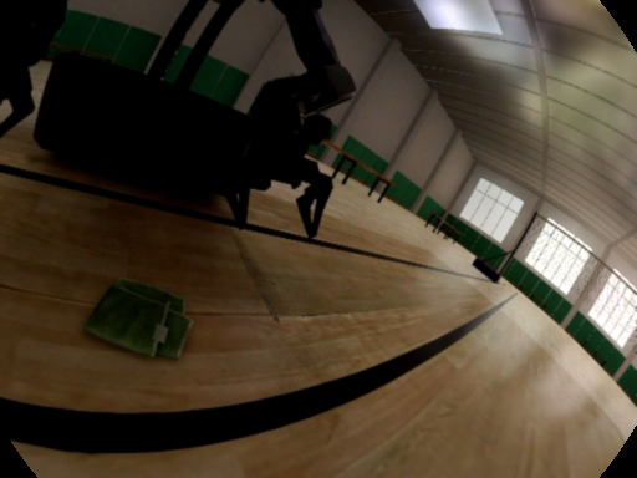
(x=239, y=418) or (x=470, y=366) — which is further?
(x=470, y=366)

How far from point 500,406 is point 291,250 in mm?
676

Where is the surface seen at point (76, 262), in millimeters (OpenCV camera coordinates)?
(-322, 31, 228)

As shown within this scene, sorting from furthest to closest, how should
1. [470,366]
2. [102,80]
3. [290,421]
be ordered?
[470,366] → [102,80] → [290,421]

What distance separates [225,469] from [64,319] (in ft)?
0.73

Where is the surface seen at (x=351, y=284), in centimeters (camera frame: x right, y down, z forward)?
(8.5, 11.7, 64.6)

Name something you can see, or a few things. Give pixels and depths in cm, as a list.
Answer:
- green cloth (132, 329): 20.8 cm

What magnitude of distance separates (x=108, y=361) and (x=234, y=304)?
0.21 m

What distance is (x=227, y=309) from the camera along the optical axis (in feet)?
1.11

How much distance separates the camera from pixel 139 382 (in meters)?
0.17

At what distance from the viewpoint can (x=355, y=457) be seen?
0.21m

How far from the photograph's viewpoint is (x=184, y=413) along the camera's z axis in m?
0.17

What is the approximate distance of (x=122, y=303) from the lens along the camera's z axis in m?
0.23

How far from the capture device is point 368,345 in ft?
1.43

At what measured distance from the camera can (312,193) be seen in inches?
14.05

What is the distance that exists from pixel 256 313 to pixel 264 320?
17mm

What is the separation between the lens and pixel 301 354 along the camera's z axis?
1.102 ft

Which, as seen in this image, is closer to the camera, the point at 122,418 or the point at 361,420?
the point at 122,418
